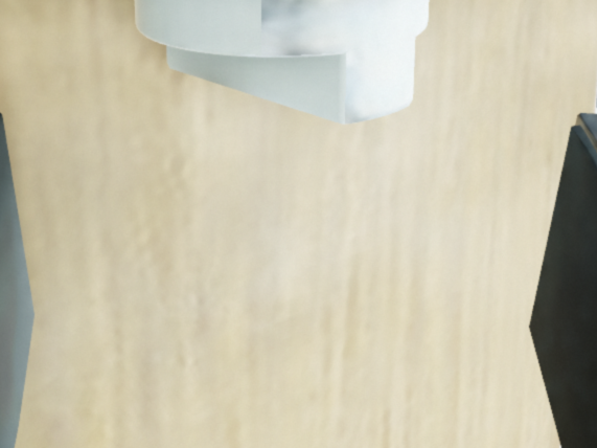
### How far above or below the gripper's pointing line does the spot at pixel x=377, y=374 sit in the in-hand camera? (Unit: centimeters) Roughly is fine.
7 centimeters down

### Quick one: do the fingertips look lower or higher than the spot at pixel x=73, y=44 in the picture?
Lower

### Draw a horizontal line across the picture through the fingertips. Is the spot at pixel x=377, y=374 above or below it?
Below

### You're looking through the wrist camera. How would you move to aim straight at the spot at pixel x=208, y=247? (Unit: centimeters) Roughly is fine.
1 centimeter left, then 3 centimeters down

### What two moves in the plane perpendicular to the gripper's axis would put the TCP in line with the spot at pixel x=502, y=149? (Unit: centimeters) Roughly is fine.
4 centimeters right, 4 centimeters down

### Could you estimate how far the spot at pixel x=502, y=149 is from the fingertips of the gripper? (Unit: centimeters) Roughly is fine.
9 centimeters

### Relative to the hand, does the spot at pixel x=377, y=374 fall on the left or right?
Right

